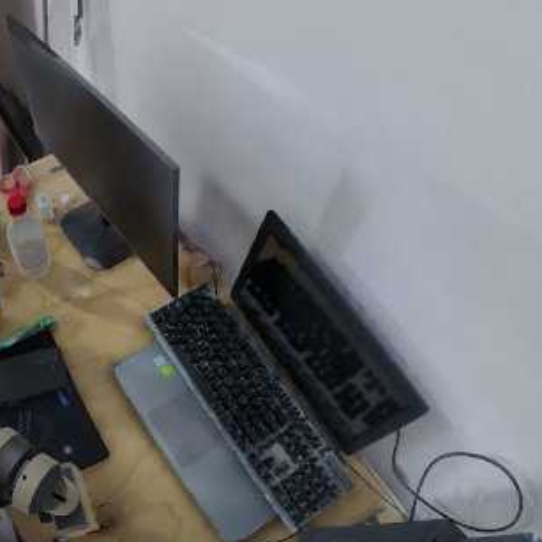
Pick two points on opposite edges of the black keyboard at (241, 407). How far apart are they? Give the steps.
True span ≈ 13.2 cm
Opposite edges: (217, 425), (280, 380)
Span in the image = √((280 − 217)² + (425 − 380)²) = 77 px
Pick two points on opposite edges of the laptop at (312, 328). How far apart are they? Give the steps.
True span ≈ 36.3 cm
Opposite edges: (251, 245), (389, 434)
Span in the image = √((389 − 251)² + (434 − 245)²) = 234 px
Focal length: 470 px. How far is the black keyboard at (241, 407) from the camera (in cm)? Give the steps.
Distance from the camera = focal length × true span / span in the image = 470 × 13.2 / 77 = 80.6 cm
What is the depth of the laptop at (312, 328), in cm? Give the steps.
Distance from the camera = focal length × true span / span in the image = 470 × 36.3 / 234 = 72.9 cm
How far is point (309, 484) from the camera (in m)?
0.722
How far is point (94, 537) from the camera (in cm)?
66.9
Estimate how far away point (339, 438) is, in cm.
77.4
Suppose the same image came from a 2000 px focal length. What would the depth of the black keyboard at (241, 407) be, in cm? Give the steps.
Distance from the camera = focal length × true span / span in the image = 2000 × 13.2 / 77 = 342.9 cm
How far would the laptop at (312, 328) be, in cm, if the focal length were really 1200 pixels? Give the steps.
Distance from the camera = focal length × true span / span in the image = 1200 × 36.3 / 234 = 186.2 cm
